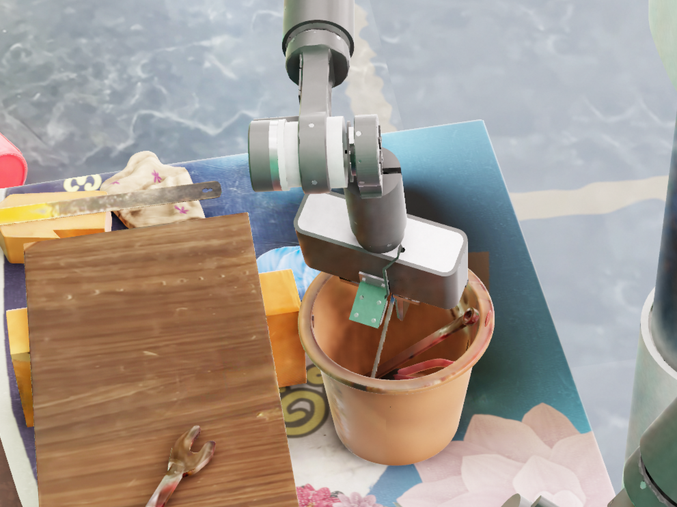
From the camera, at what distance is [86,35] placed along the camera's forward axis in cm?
352.7

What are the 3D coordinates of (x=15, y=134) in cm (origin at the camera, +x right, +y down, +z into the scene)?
(-54.3, -20.0, 335.0)

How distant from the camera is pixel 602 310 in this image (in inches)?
119.57

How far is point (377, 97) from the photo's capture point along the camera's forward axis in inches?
133.45

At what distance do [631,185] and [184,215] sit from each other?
4.368 ft

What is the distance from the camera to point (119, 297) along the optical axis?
1820mm

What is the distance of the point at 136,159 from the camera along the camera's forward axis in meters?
2.128

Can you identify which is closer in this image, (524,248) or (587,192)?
(524,248)

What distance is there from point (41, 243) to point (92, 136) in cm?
148.9

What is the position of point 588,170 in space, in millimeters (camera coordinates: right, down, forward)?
(407, -135, 3251)

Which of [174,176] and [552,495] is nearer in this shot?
[552,495]

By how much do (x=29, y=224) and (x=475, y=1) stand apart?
1.690m

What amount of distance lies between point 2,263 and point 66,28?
156.2cm

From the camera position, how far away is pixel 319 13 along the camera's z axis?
5.333 feet

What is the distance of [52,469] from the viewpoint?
5.532 feet

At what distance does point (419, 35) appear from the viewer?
350.2 centimetres

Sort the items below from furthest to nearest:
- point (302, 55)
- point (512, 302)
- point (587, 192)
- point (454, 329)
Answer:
point (587, 192) > point (512, 302) > point (454, 329) > point (302, 55)
